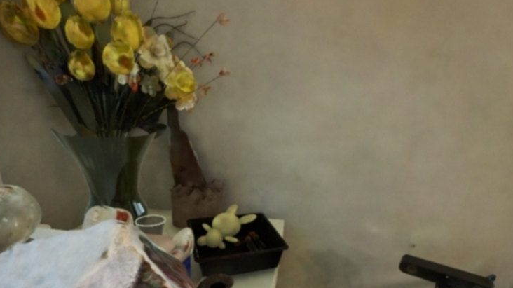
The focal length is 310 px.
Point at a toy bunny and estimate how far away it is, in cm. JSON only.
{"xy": [216, 233], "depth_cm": 63.2}
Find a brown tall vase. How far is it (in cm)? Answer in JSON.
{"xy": [192, 186], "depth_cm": 72.6}
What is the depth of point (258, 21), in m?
0.680
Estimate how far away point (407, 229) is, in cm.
82.3
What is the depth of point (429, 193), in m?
0.789
